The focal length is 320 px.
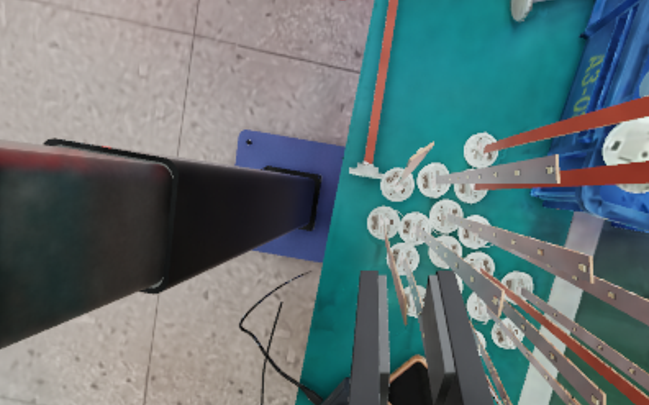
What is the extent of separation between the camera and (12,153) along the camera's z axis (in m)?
0.26

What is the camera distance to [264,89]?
3.897ft

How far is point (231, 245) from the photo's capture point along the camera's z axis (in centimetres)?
57.0

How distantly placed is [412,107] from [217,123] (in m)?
0.97

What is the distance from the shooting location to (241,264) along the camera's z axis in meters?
1.23

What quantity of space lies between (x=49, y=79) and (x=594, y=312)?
67.45 inches

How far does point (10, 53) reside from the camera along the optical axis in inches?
53.68

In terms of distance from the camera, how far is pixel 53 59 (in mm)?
1334

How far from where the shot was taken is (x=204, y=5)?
3.998 ft

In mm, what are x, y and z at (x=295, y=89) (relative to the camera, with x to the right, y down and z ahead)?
(-73, -380, 1166)

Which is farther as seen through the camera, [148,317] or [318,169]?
[148,317]

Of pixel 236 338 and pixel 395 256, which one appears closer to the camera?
pixel 395 256

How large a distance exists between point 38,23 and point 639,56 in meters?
1.71

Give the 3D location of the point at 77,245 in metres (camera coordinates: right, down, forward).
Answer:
(-0.200, 0.040, 0.306)

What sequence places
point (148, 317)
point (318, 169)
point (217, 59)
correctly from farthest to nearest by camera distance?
point (148, 317) → point (217, 59) → point (318, 169)

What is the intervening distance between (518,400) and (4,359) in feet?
6.12

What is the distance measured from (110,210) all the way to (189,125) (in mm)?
986

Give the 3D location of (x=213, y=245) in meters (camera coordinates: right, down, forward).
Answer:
(-0.155, 0.069, 0.510)

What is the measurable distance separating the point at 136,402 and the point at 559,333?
1.61 metres

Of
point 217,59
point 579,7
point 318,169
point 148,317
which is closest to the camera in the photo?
point 579,7

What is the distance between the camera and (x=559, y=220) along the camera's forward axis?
1.170 ft

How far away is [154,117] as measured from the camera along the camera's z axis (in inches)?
50.01

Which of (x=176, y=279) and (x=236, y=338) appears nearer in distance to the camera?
(x=176, y=279)
